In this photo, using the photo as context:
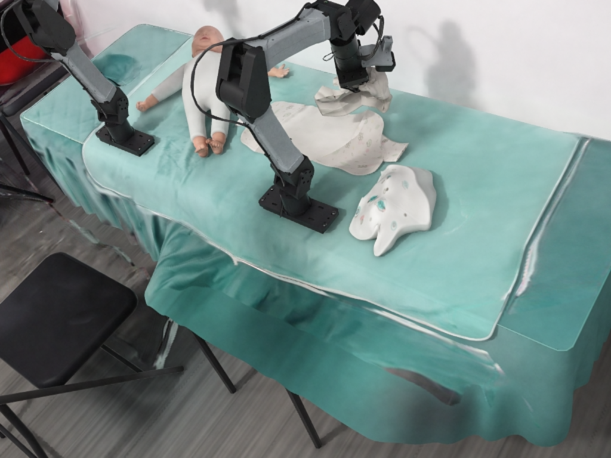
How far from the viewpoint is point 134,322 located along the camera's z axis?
218.5cm

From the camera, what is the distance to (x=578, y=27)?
4.265 ft

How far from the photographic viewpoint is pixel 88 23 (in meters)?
2.57

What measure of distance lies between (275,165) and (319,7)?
1.111 ft

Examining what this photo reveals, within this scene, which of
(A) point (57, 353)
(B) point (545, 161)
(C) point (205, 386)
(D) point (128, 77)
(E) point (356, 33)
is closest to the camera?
(E) point (356, 33)

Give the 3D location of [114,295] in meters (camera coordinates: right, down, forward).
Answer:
(-0.554, 0.193, 1.738)

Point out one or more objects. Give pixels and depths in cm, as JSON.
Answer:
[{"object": "black seat", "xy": [56, 310], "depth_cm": 174.1}, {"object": "dark furniture leg", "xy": [203, 347], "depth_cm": 169.7}, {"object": "white baby clothes", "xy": [393, 193], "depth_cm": 131.5}]

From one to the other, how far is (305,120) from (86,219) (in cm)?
136.6

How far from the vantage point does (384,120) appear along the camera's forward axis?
5.228ft

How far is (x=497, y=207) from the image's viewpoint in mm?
1332

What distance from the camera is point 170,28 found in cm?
223.1

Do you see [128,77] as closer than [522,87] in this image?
No

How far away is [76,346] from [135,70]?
3.248 feet

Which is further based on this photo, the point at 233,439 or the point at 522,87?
the point at 233,439

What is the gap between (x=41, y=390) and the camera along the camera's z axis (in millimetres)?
1545

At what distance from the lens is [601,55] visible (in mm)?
1316

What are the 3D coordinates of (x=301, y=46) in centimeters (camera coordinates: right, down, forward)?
(-0.9, -35.3, 115.3)

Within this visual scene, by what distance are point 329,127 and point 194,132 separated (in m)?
0.37
